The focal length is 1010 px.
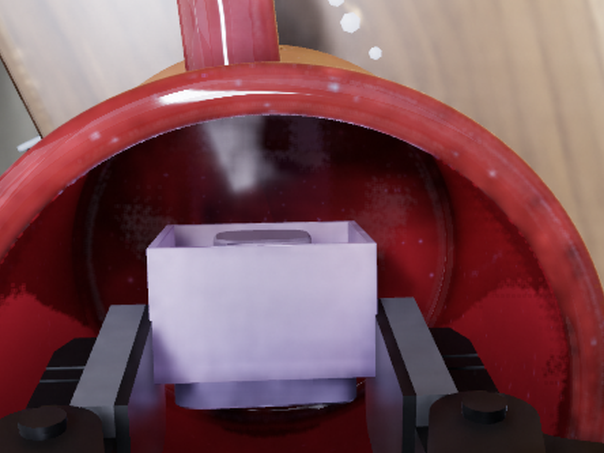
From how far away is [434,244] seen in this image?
20.5 cm

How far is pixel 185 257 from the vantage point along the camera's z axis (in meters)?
0.140

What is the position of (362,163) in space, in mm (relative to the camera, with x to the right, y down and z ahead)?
(12, -12, 200)

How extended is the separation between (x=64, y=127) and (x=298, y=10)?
0.086 metres

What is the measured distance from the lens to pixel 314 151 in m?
0.199

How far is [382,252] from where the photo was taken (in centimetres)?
20.5

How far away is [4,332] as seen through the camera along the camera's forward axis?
151 millimetres

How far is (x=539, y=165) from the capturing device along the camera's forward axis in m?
0.208

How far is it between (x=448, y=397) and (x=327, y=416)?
102 millimetres

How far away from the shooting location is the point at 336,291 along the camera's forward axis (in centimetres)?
14.1

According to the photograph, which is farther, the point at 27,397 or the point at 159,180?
the point at 159,180

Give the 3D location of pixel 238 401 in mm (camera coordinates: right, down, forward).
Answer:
(-9, 25, 145)

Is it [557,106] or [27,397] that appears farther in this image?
[557,106]

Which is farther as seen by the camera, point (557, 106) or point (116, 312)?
point (557, 106)

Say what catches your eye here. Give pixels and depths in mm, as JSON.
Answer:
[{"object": "purple toy brick", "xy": [219, 304], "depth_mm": 141}]

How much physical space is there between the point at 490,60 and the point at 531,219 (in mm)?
82

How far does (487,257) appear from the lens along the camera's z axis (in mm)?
176
